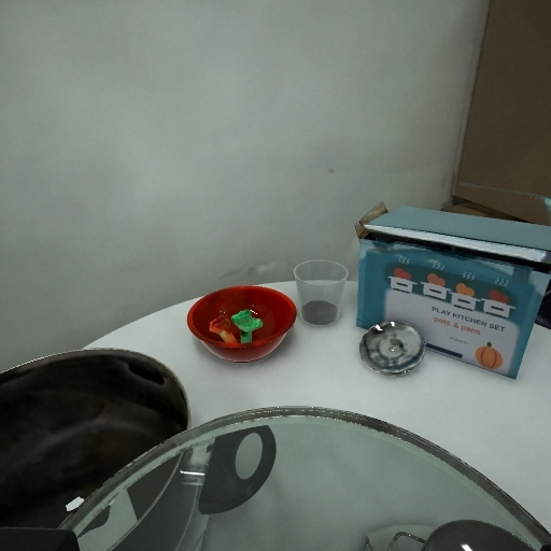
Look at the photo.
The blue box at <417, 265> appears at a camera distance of 53 centimetres.
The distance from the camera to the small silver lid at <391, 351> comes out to 56 centimetres.
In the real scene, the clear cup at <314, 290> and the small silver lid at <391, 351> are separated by 14 centimetres, point to point.
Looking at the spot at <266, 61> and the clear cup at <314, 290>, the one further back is the spot at <266, 61>.
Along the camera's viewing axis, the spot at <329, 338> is 61 centimetres out.
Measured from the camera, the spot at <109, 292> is 85 centimetres away.
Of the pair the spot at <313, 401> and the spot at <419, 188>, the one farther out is the spot at <419, 188>.
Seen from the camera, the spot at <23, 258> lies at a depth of 75 centimetres.
